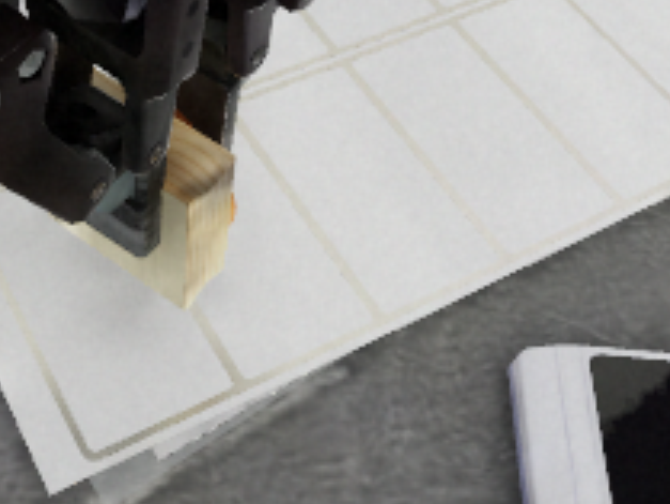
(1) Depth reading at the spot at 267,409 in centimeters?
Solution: 27.1
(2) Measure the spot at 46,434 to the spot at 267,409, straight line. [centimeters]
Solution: 6.6
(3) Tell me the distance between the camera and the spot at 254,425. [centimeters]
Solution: 26.8
